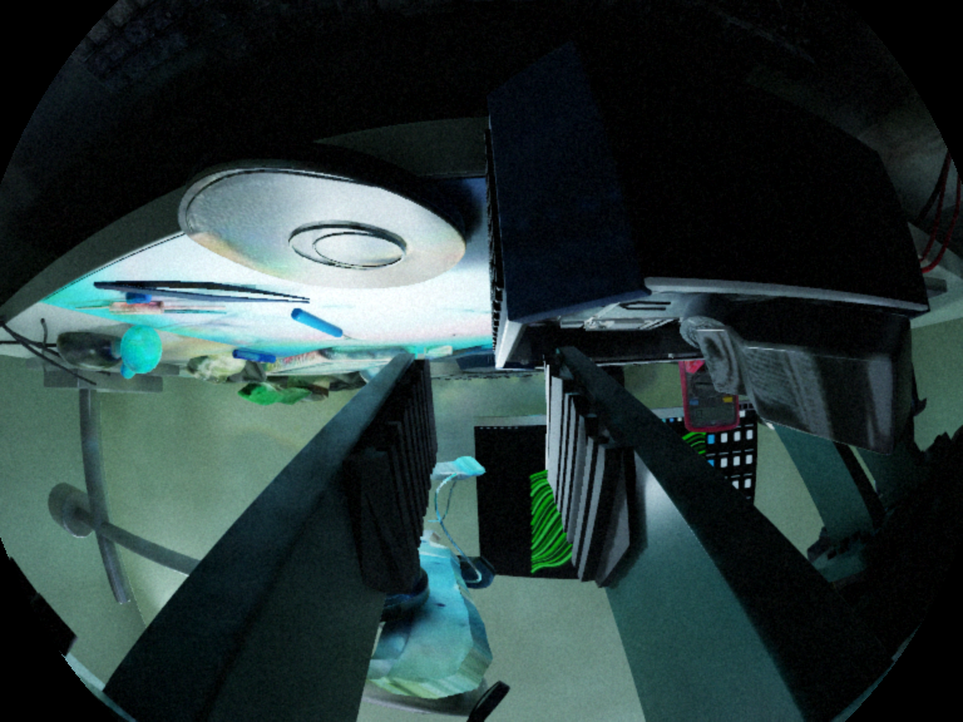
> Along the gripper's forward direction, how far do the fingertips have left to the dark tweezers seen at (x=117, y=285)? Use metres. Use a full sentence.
The along-axis distance from the fingertips to the dark tweezers seen at (x=117, y=285) works out to 0.035 m.
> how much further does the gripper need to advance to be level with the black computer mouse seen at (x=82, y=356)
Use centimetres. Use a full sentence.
For the fingertips to be even with the black computer mouse seen at (x=82, y=356), the arm must advance 8.4 cm.
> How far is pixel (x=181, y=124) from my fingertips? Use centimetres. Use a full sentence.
Distance from the claw tips to pixel (x=181, y=124) is estimated at 34.7 cm.
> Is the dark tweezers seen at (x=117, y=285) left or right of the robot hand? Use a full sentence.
Horizontally, the dark tweezers seen at (x=117, y=285) is offset from the gripper to the left.
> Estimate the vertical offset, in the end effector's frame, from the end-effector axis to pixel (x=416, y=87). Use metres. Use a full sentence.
The up/down offset of pixel (x=416, y=87) from the tool axis, in the end effector's frame, is 0.172 m up.
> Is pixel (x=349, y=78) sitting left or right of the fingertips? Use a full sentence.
Relative to the end effector, pixel (x=349, y=78) falls on the left.
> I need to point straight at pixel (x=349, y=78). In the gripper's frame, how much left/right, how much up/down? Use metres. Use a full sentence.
In the end effector's frame, pointing the fingers straight at pixel (x=349, y=78) calls for a shift of 0.099 m left and 0.177 m up.
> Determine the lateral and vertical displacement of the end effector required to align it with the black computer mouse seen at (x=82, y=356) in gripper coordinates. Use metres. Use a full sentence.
The alignment correction needed for the black computer mouse seen at (x=82, y=356) in the gripper's frame is 0.349 m left and 0.011 m down.
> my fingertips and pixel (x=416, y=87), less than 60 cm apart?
Yes.
